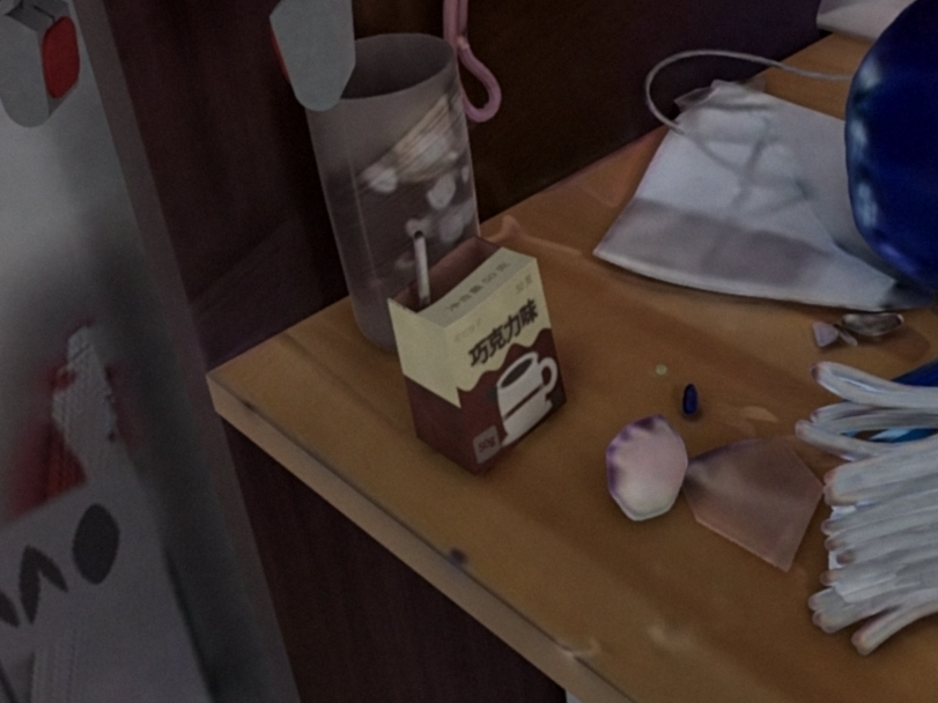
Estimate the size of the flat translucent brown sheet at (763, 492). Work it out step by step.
True size ≈ 5.9 cm
Endpoints: (698, 455), (810, 519)
Size in pixels = sqrt((810 - 698)^2 + (519 - 455)^2) = 129 px
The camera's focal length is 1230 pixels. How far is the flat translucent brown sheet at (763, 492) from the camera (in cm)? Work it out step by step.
Depth = focal length * true size / size in pixels = 1230 * 5.9 / 129 = 56.3 cm
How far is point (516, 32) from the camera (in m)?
0.76
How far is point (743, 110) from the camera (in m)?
0.84
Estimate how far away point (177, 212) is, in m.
0.63
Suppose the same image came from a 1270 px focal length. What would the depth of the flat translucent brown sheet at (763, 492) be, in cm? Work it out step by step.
Depth = focal length * true size / size in pixels = 1270 * 5.9 / 129 = 58.1 cm
